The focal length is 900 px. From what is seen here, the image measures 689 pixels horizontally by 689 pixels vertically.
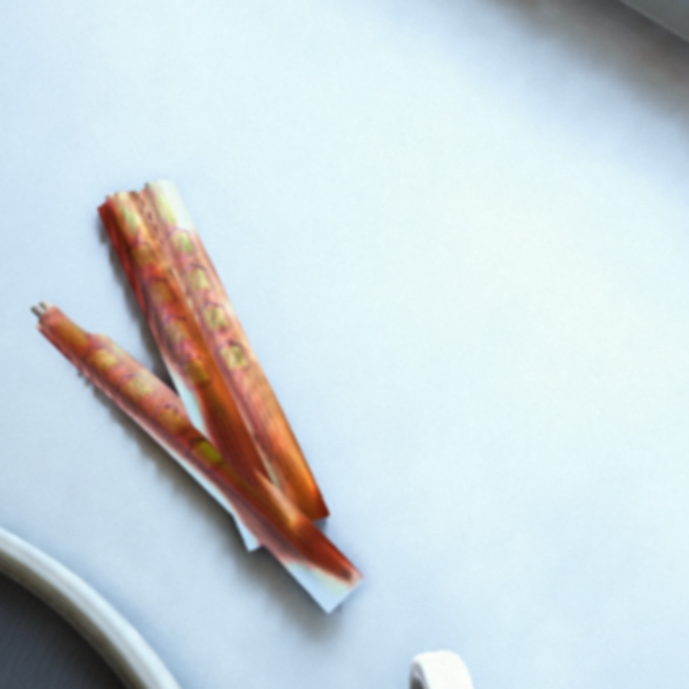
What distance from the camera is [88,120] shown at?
1.805ft

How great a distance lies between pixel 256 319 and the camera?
1.625ft

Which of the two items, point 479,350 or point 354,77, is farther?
point 354,77

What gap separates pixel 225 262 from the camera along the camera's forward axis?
51.0 cm

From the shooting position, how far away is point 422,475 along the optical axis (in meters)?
0.460

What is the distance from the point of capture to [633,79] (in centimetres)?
59.2

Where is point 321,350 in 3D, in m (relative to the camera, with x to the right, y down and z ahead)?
(-0.013, 0.003, 0.489)

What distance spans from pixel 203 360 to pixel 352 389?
8.0 cm

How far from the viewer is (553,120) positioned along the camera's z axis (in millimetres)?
572

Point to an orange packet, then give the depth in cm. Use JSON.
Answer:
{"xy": [166, 207], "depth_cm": 52.0}

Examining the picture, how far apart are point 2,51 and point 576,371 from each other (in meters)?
0.399

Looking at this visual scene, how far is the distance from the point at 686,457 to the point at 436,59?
29.5cm

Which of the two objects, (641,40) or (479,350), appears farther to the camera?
(641,40)

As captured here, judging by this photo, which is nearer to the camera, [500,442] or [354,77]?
[500,442]

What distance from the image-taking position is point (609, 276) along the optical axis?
1.711 feet

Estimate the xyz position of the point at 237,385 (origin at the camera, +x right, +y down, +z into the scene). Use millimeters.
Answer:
(-56, 21, 470)

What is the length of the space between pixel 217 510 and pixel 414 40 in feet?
1.101

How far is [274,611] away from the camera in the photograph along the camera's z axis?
0.424 metres
